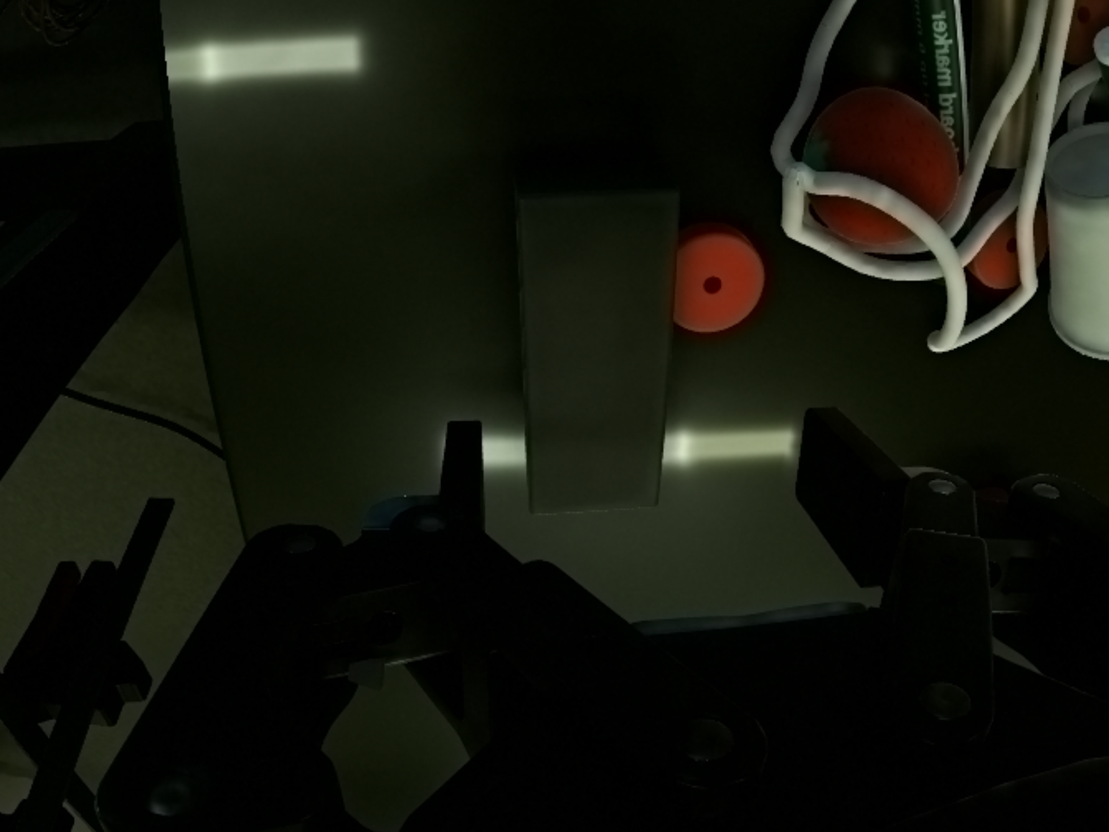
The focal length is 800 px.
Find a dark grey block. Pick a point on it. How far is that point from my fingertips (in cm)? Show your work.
Where the fingertips would meet: pixel (641, 446), depth ≈ 16.6 cm
Dark grey block: pixel (589, 368), depth ≈ 24.8 cm
Forward = object depth − fingertip depth = 24.8 − 16.6 = 8.2 cm
Right of the fingertips ≈ 0.1 cm
Down from the fingertips ≈ -1.0 cm
Total distance = √(forward² + right² + down²) = √(8.2² + 0.1² + (-1.0)²) = 8.3 cm
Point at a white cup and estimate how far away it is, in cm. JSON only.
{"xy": [1093, 189], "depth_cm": 20.0}
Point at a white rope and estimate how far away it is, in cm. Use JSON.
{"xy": [796, 215], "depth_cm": 21.2}
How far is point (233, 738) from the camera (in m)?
0.070
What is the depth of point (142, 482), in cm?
126.9
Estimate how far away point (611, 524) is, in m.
0.316
